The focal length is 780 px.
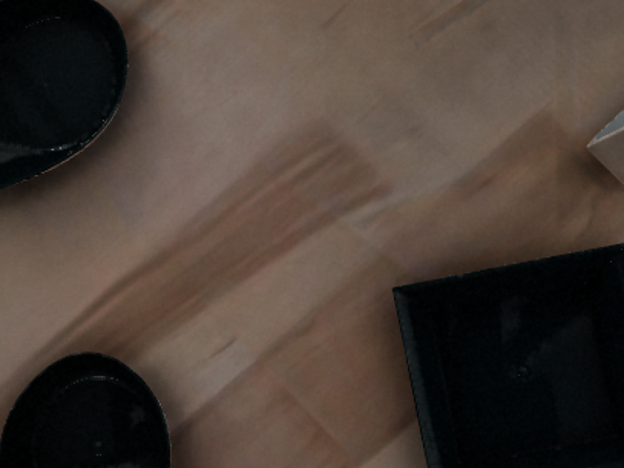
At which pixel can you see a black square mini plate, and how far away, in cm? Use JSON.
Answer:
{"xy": [551, 365], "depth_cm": 21.7}

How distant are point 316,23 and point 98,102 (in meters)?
0.068

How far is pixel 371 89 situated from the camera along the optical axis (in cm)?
22.7

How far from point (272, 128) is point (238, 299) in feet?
0.167

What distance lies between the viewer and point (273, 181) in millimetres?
229

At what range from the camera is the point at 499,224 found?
0.222 m

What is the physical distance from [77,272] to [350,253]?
0.081 meters

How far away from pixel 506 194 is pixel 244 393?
0.095 metres

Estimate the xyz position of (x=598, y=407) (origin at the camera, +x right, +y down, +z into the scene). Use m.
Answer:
(0.079, 0.048, 0.216)

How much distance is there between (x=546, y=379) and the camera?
0.712ft

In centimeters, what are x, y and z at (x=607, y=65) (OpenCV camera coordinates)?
(8.3, -4.7, 22.1)

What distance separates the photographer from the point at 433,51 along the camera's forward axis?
225 mm

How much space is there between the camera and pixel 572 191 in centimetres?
22.1

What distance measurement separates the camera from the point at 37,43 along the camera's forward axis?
0.234m

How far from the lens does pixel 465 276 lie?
0.207 metres
